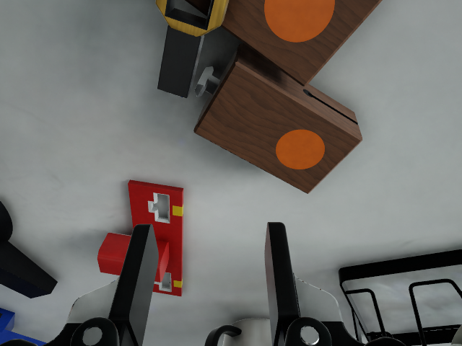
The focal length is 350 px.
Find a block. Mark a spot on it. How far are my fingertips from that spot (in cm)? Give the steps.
Where the fingertips would meet: pixel (210, 234), depth ≈ 13.6 cm
Block: pixel (300, 128), depth ≈ 19.5 cm
Ahead = object depth - fingertip depth = 19.5 - 13.6 = 5.9 cm
Right of the fingertips ≈ 4.7 cm
Down from the fingertips ≈ -4.9 cm
Total distance = √(ahead² + right² + down²) = √(5.9² + 4.7² + (-4.9)²) = 9.0 cm
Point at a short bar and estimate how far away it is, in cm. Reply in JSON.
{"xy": [170, 262], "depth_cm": 33.1}
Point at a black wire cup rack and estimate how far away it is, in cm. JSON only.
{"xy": [451, 256], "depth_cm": 27.6}
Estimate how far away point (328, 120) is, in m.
0.19
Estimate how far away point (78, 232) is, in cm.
33.0
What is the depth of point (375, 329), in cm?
36.7
